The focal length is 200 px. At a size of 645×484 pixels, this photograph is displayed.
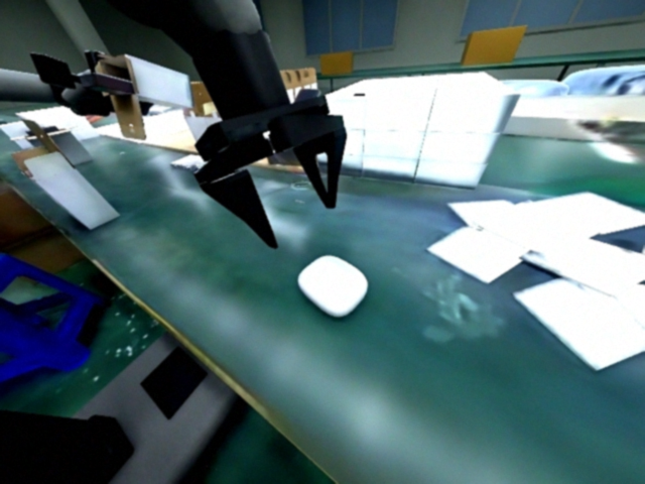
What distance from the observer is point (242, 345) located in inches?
8.05

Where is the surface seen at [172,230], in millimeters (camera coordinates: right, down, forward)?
(-280, -22, 366)

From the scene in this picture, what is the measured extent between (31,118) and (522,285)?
1.759 meters

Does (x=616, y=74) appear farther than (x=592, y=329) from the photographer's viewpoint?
Yes

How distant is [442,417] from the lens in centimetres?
15.3

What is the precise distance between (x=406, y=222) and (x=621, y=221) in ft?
0.982

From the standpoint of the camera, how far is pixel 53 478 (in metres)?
0.464

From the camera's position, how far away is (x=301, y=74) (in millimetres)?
721

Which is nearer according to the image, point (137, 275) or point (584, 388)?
point (584, 388)

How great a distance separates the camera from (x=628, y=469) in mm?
128

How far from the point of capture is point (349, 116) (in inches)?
15.21

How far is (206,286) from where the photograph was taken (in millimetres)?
264

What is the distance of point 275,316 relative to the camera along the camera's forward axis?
0.225 metres

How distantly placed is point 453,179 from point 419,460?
16.45 inches

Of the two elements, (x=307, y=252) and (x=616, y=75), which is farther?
(x=616, y=75)

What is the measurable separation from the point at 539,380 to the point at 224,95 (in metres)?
0.333

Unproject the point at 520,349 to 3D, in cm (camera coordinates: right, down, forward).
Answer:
(18.5, 10.0, 18.2)
